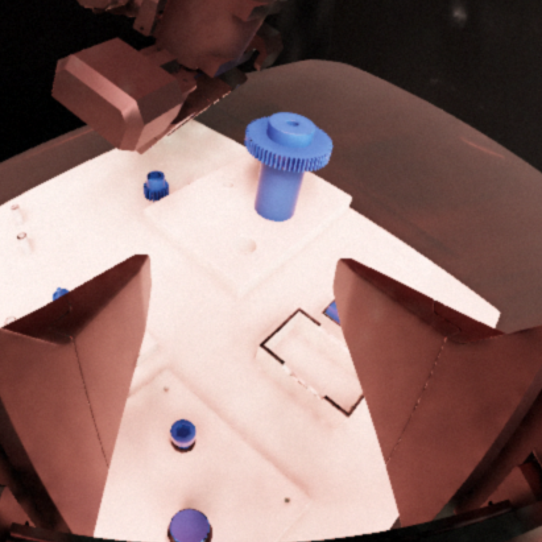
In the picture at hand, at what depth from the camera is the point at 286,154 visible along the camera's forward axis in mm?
250

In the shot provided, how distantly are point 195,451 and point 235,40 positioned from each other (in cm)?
22.4

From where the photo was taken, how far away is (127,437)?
18.5 cm

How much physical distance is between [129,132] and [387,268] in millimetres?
225

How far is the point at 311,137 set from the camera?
0.259 metres

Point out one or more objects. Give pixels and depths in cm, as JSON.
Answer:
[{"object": "blue cylinder", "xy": [193, 532], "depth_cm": 12.8}]

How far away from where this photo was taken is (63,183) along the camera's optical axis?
322mm

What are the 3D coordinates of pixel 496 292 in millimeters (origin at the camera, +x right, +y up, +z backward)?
(212, -19, -331)

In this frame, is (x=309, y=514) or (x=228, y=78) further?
(x=228, y=78)

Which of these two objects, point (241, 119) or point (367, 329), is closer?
point (367, 329)

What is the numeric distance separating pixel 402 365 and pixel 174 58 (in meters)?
0.201

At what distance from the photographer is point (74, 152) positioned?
1.207 ft

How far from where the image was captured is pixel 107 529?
0.494 feet

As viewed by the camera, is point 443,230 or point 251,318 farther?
point 443,230

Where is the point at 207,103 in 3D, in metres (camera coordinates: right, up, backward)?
(-0.044, 0.123, -0.268)

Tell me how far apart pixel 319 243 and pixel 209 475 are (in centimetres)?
20.0

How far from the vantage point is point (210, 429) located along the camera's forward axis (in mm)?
197

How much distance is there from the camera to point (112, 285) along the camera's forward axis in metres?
0.078
